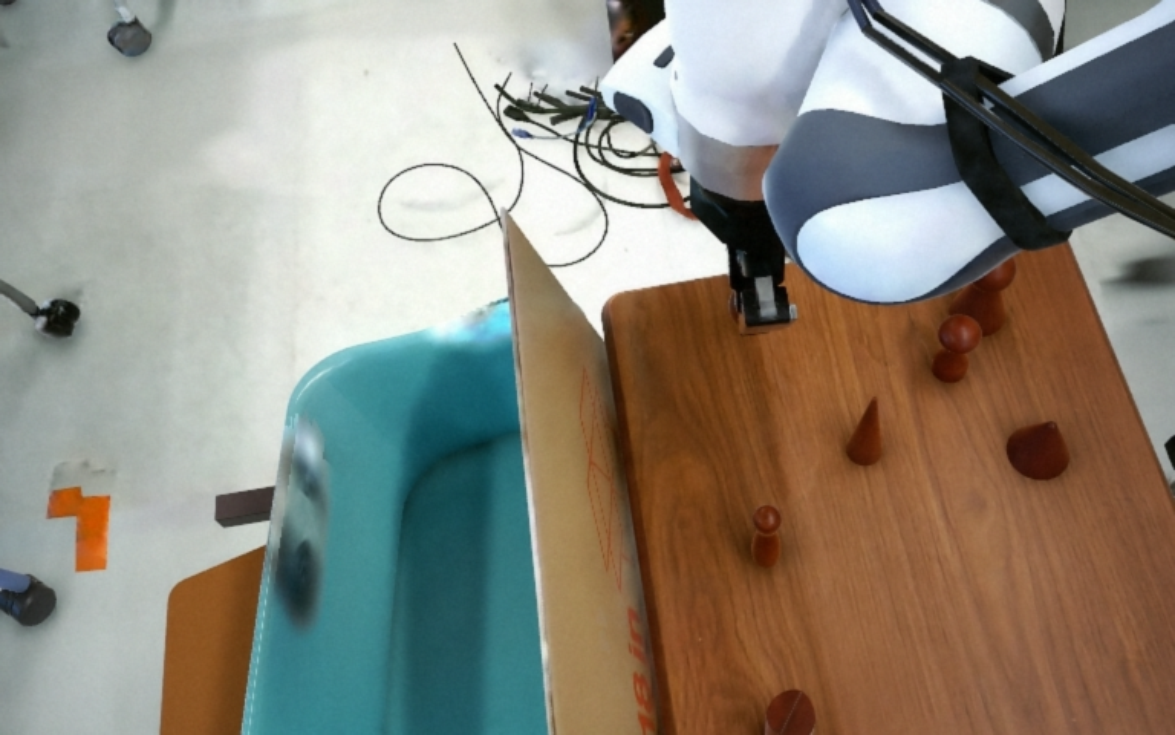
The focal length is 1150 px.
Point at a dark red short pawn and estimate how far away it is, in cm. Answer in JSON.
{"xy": [953, 348], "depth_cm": 75.2}
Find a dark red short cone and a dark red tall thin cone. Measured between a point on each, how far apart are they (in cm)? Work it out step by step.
Dark red short cone: at (1025, 454), depth ≈ 74.7 cm
Dark red tall thin cone: at (862, 443), depth ≈ 75.3 cm
Gap across the image ≈ 10.5 cm
Depth gap = 75.3 − 74.7 = 0.6 cm
Distance = √(gap across the image² + depth gap²) = √(10.5² + 0.6²) = 10.5 cm
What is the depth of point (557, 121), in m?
1.918
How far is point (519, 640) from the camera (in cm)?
88.3
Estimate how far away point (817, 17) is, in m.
0.506
